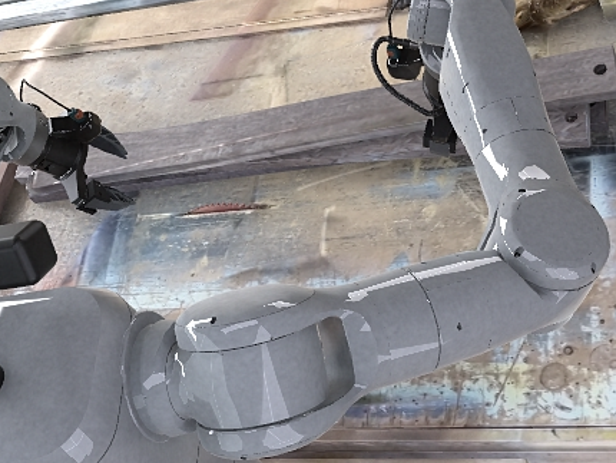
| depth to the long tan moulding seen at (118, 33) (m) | 1.98 |
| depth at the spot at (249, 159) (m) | 1.68 |
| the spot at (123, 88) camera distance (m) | 1.92 |
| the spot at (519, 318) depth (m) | 1.03 |
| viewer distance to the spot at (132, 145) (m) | 1.76 |
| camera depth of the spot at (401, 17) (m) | 1.76 |
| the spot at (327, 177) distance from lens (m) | 1.67 |
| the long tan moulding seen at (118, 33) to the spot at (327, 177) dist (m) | 0.53 |
